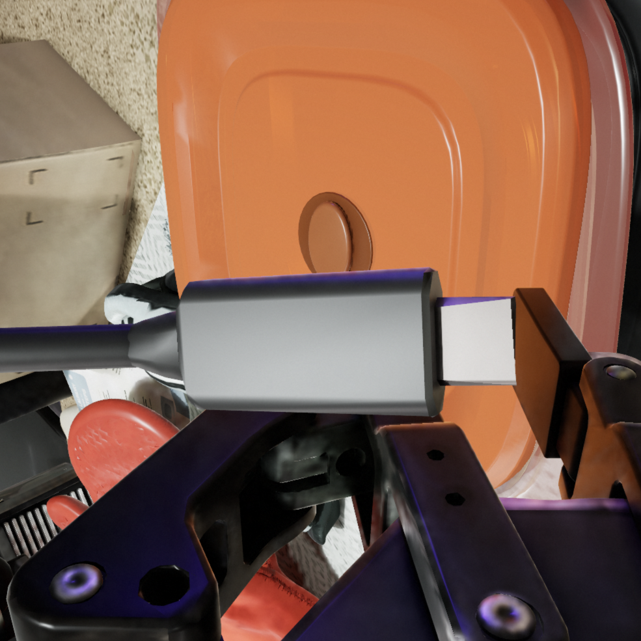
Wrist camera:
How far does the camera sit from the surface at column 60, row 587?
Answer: approximately 81 mm
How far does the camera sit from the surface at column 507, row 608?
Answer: approximately 73 mm
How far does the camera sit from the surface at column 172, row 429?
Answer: approximately 540 mm
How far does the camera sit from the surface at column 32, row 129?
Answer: approximately 540 mm
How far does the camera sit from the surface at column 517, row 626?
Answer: approximately 71 mm
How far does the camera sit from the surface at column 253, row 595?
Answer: approximately 503 mm
